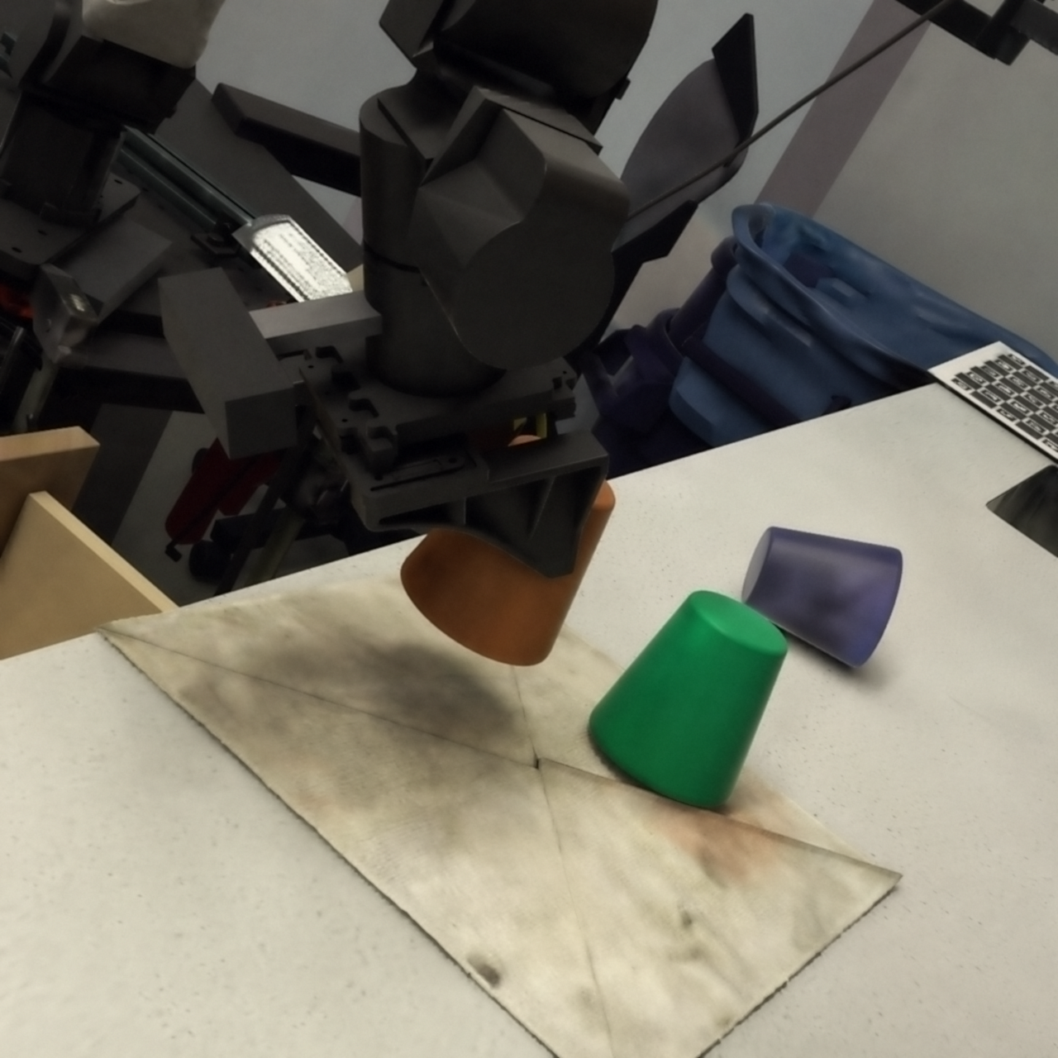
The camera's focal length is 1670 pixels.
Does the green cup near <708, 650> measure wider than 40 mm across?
yes

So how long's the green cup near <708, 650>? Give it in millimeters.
roughly 98 mm

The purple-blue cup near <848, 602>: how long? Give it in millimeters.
roughly 94 mm

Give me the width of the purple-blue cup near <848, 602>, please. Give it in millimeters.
roughly 66 mm

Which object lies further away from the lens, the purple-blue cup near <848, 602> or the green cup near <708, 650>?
the purple-blue cup

